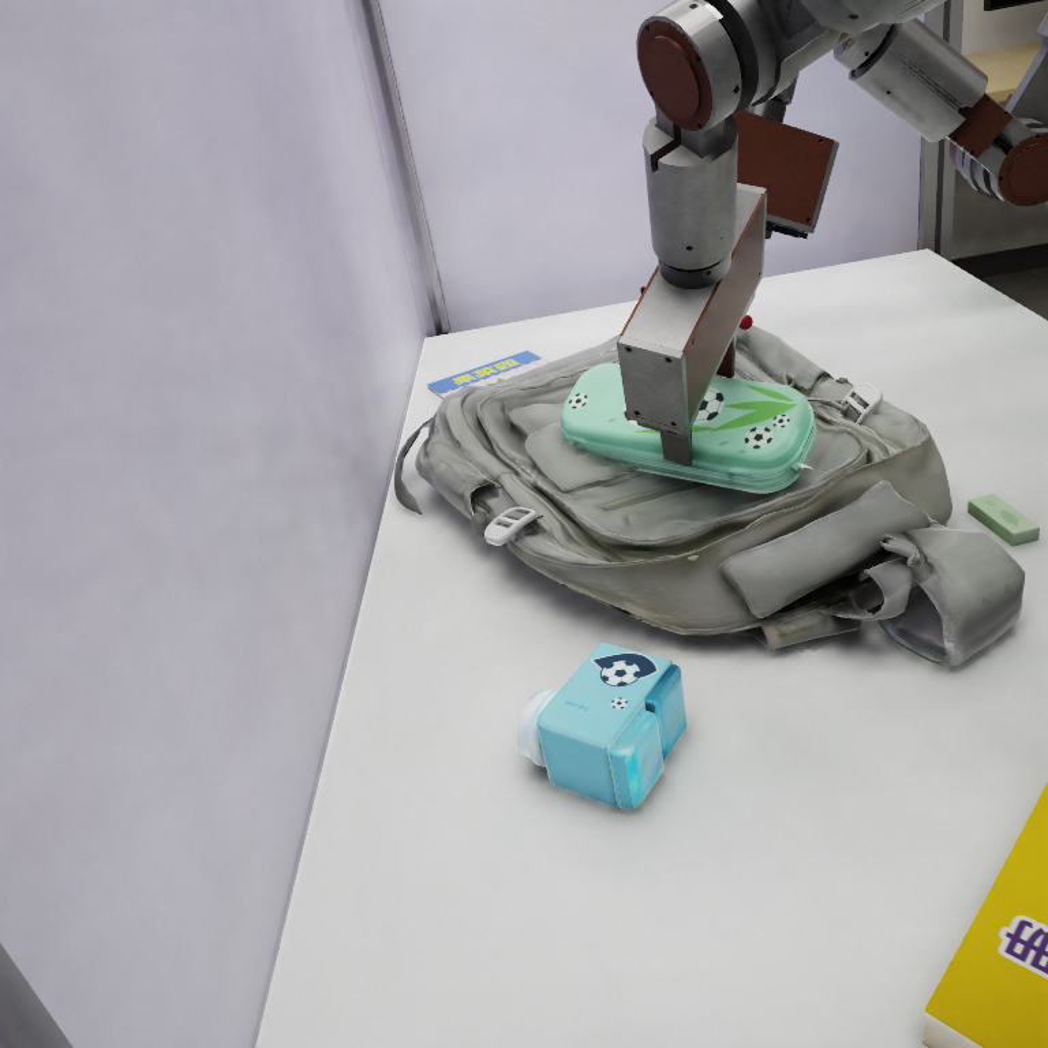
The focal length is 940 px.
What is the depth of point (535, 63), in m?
1.22
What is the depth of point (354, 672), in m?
0.67
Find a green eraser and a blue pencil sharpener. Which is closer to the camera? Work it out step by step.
Green eraser: at (994, 506), depth ≈ 68.7 cm
Blue pencil sharpener: at (597, 715), depth ≈ 51.4 cm
Compare the depths: 51.4 < 68.7
Answer: blue pencil sharpener
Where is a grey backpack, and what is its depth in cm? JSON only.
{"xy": [732, 564], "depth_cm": 59.3}
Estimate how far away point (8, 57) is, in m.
0.35
